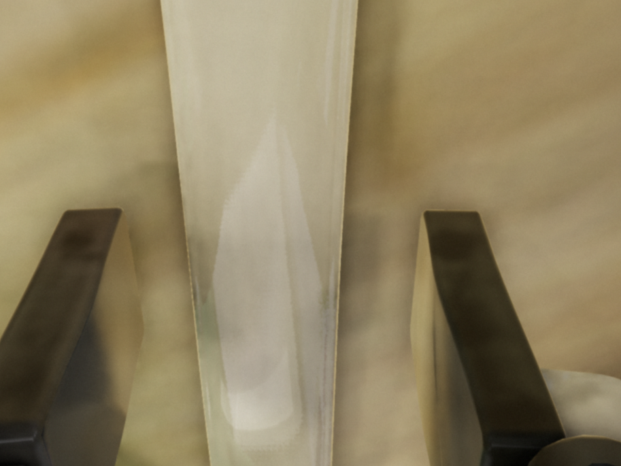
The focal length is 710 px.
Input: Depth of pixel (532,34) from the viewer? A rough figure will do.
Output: About 4 in from the camera.
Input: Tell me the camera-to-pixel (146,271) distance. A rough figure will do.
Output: I'd say 4 in.
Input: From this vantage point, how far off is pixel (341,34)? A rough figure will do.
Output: Pixel (341,34) sits about 3 in away.
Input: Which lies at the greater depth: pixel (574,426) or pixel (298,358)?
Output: Pixel (298,358) is the more distant one.
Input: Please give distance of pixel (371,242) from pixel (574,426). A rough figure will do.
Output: It's about 2 in.
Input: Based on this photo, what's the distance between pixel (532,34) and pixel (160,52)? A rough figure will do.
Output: ~2 in
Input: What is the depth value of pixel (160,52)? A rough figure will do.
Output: Roughly 4 in from the viewpoint.
